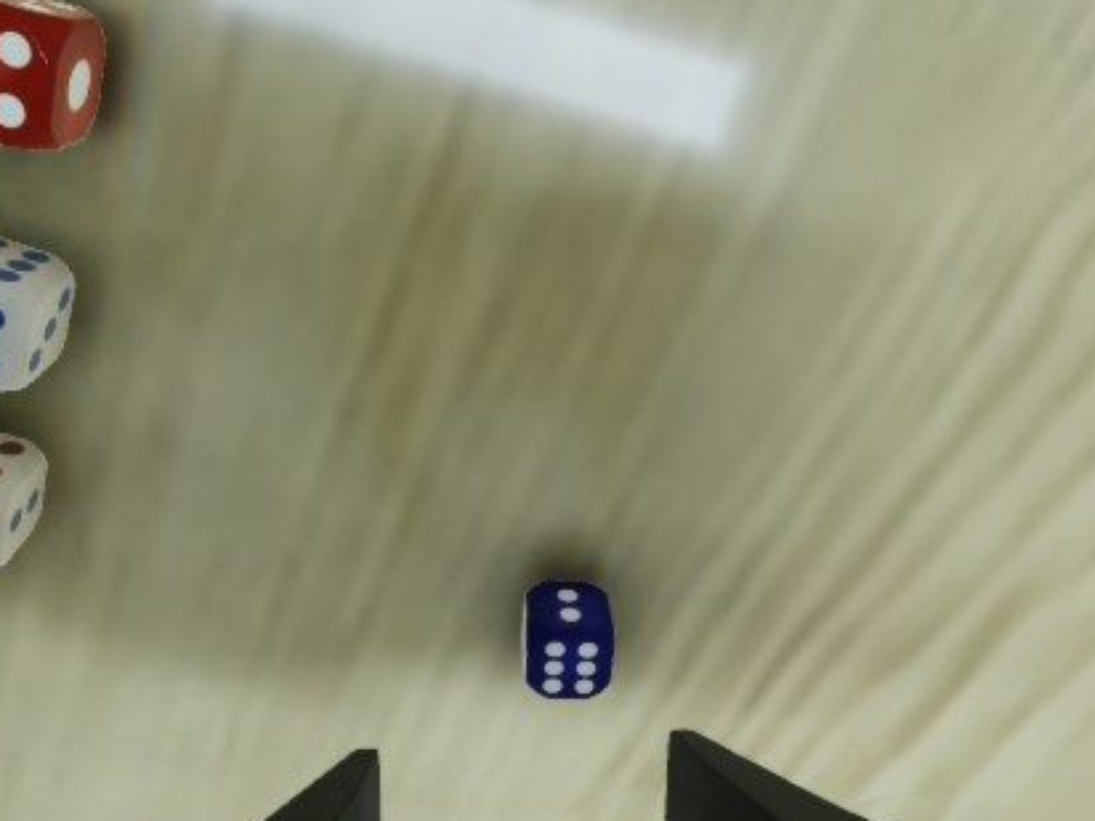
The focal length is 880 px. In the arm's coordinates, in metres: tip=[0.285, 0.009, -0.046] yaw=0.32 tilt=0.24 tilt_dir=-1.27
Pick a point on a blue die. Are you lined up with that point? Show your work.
Blue die: at (586, 644)
Spot straight below the gripper: (514, 626)
Error right in the image ≈ 0.010 m
Error up in the image ≈ 0.007 m (as if seen from straight overhead; perspective puts the point's pixel below the landing spot)
Image right, in the arm's axes = (cos(yaw), sin(yaw)) = (cos(0.32), sin(0.32)) = (0.949, 0.315)
Image up, in the arm's axes = (-sin(yaw), cos(yaw)) = (-0.315, 0.949)
Move = error right * image right + error up * image up = 0.010 * (0.949, 0.315) + 0.007 * (-0.315, 0.949) = (0.007, 0.010) m
Goal = tip + move = (0.285, 0.009) + (0.007, 0.010) = (0.292, 0.019) m
Distance to move = sqrt(0.007^2 + 0.010^2) = 0.012 m
Lined up (within 0.02 m)? 0.012 < 0.02, so yes
